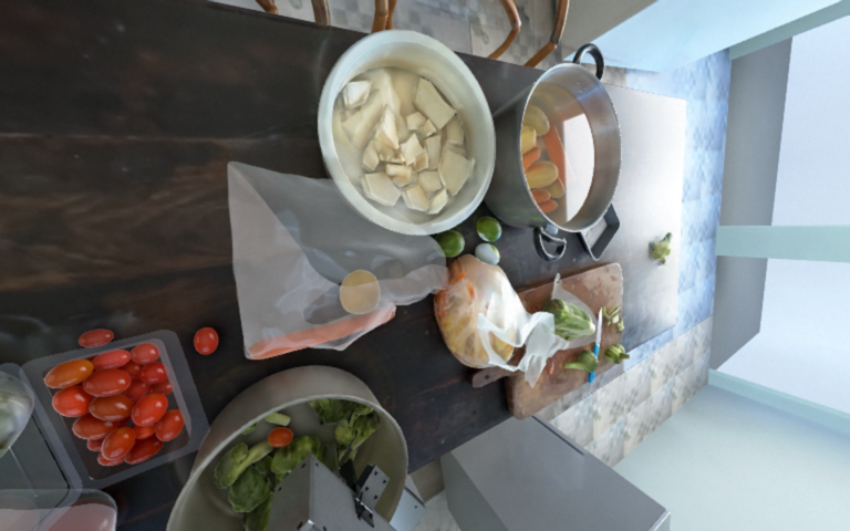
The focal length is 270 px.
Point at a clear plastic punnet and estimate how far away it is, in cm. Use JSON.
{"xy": [34, 488], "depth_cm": 25.2}
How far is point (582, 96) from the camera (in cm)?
46.5
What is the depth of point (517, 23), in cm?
70.9
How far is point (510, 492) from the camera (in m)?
1.083
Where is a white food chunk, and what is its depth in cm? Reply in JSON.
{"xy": [354, 95], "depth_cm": 31.4}
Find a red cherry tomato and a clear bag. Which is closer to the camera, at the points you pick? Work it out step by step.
Red cherry tomato: pixel (118, 382), depth: about 26.8 cm
Clear bag: pixel (306, 248), depth: about 35.0 cm
Compare the depths: 26.8 < 35.0
Closer to the camera: red cherry tomato
